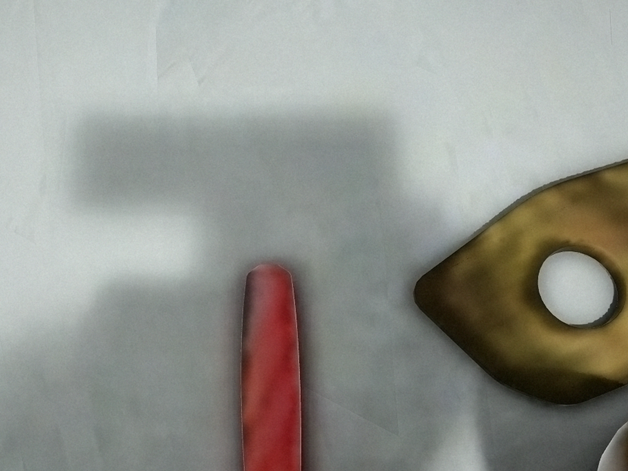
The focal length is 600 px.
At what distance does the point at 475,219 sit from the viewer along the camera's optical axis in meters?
0.186

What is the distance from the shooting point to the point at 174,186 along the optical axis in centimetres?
18.9

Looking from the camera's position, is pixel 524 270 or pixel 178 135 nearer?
pixel 524 270

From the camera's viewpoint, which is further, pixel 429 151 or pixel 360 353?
pixel 429 151

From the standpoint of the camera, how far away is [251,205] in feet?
0.614

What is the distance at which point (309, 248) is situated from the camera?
7.16 inches

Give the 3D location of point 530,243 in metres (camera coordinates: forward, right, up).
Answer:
(0.177, 0.063, -0.002)

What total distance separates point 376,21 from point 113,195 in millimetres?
109

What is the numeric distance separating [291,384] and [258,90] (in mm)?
100

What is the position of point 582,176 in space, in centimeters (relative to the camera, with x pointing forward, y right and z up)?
(18.4, 8.0, 1.8)

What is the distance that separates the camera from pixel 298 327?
172 mm

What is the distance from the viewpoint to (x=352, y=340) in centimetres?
17.1

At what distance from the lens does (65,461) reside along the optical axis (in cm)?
15.7

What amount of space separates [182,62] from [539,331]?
0.144 m

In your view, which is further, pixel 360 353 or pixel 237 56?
pixel 237 56

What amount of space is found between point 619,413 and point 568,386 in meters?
0.016

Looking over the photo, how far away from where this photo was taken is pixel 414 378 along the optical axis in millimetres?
167
